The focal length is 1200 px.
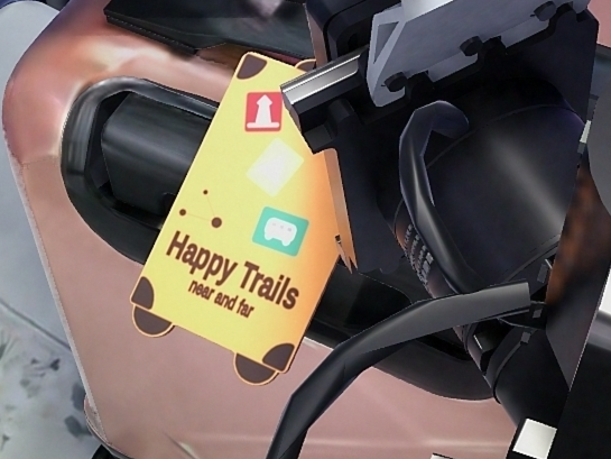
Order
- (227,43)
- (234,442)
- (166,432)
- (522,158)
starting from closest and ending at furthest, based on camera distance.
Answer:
(522,158) < (227,43) < (234,442) < (166,432)

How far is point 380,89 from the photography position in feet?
0.926

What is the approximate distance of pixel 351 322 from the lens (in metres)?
0.466

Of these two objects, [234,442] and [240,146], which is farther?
[234,442]

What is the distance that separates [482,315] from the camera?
23.6cm

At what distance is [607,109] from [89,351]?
1.473ft

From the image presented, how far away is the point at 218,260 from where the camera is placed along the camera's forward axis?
0.432 m

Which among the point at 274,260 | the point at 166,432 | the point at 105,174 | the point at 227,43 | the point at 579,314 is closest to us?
the point at 579,314

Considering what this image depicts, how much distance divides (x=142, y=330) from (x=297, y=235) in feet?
0.216

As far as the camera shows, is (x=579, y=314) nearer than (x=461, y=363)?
Yes

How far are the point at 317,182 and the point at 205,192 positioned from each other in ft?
0.138

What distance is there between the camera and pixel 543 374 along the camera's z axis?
0.268 metres

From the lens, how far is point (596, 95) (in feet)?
1.508

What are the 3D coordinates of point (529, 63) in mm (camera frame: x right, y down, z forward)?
(56, -41, 299)

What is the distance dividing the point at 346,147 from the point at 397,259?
67 mm

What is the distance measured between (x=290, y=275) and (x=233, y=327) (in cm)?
2.7

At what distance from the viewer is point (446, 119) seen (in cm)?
26.6

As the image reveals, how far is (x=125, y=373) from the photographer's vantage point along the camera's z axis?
611 mm

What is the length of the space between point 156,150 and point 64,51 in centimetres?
6.6

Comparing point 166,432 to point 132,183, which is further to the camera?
point 166,432

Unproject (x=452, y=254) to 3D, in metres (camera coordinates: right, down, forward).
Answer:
(0.029, 0.005, 0.236)

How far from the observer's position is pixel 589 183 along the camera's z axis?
0.655 ft

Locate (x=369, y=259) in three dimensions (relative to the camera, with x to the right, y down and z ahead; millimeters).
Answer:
(18, 9, 341)
